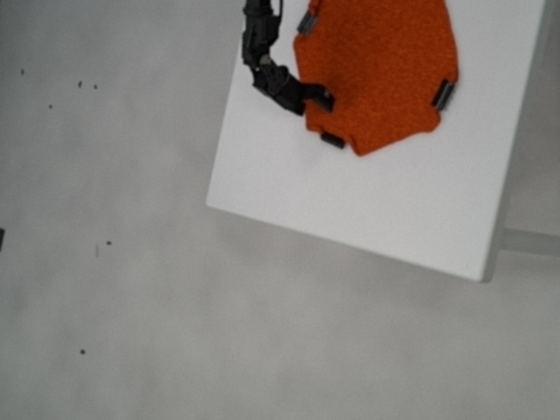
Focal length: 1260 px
Query: Depth of the surface at [451, 75] from the viewer? Answer in m. Tell me briefly.
Result: Around 1.94 m.
Query: I need to know if the surface at [378, 126] is closer than 0.91 m to the camera.
Result: No
Query: What's the depth to the surface at [315, 216]? Answer in m. Tell me briefly.
Result: The depth is 2.10 m.
Query: I need to know which is nearer the camera, the surface at [172, 63] or the surface at [397, 281]. Tell me briefly.
Result: The nearer one is the surface at [397, 281].
Query: The surface at [162, 130] — depth? Answer in m. Tell me briefly.
Result: Maybe 3.38 m.
Query: What is the distance between the camera and the surface at [131, 382]? Answer in m. Tell me briefly.
Result: Depth: 3.37 m.
Query: How far do you reckon the surface at [451, 75] is from the surface at [172, 63]? Answer in m. Tell me briefly.
Result: ~1.55 m
Query: Distance from the surface at [162, 130] to the surface at [131, 382]? Answer in m. Tell me briefly.
Result: roughly 0.68 m
